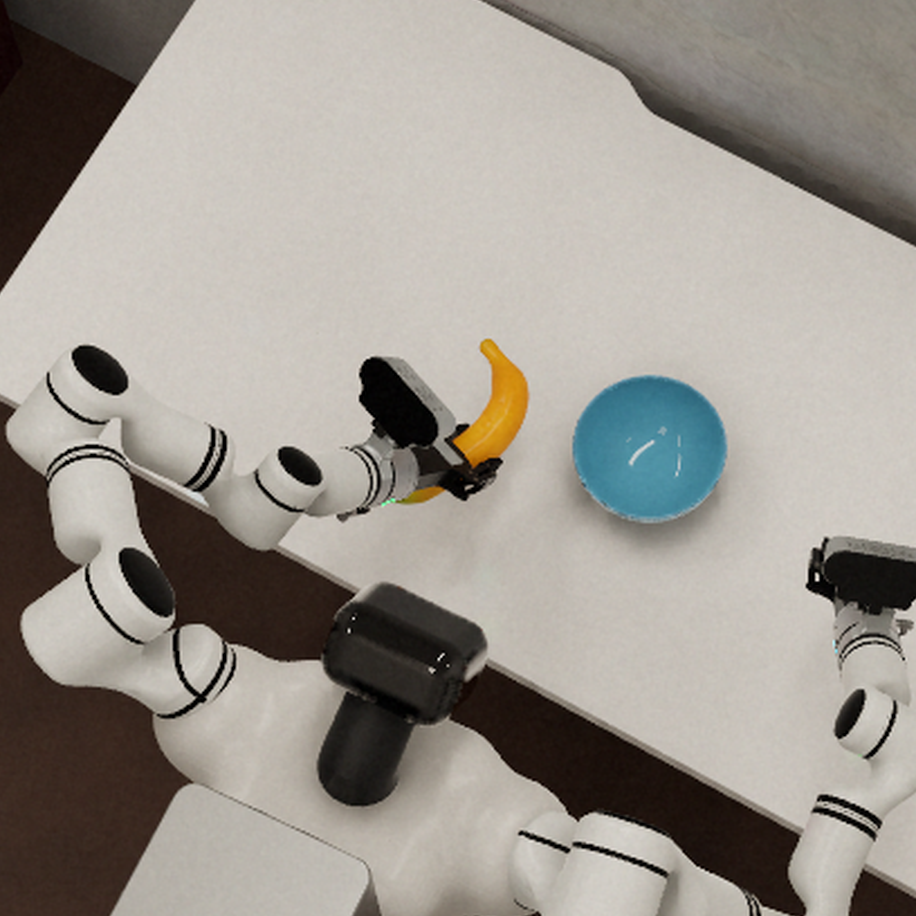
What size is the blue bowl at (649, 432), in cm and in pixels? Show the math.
Physical size ≈ 14.3 cm
Opposite edges: (597, 500), (702, 395)
Apparent size = √((702 - 597)² + (500 - 395)²) = 148 px
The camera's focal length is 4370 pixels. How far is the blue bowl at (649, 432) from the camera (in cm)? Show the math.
Distance from the camera = focal length · physical size / apparent size = 4370 · 14.3 / 148 = 422.2 cm
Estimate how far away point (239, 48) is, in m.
4.41
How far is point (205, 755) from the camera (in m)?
3.58
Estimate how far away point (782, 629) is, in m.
4.16
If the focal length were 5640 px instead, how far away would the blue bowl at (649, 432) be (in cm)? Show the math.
Distance from the camera = focal length · physical size / apparent size = 5640 · 14.3 / 148 = 544.9 cm
